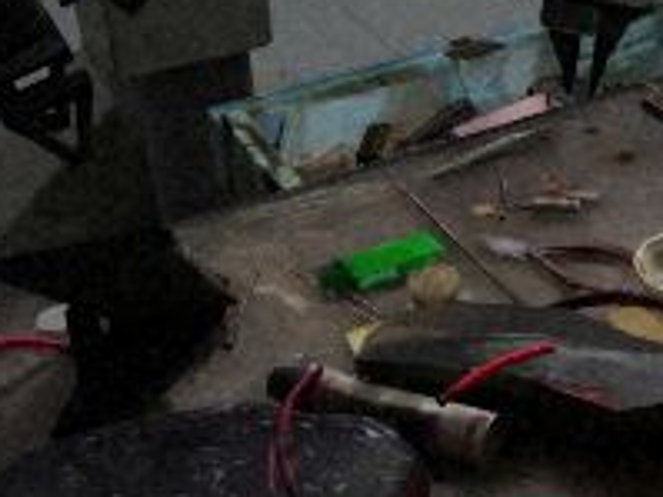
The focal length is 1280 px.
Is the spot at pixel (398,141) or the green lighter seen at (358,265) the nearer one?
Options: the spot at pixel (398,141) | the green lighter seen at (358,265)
the green lighter seen at (358,265)
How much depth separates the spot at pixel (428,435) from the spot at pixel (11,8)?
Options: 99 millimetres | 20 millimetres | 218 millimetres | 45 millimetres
218 millimetres
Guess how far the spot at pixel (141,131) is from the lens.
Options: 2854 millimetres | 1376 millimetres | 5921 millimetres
1376 millimetres
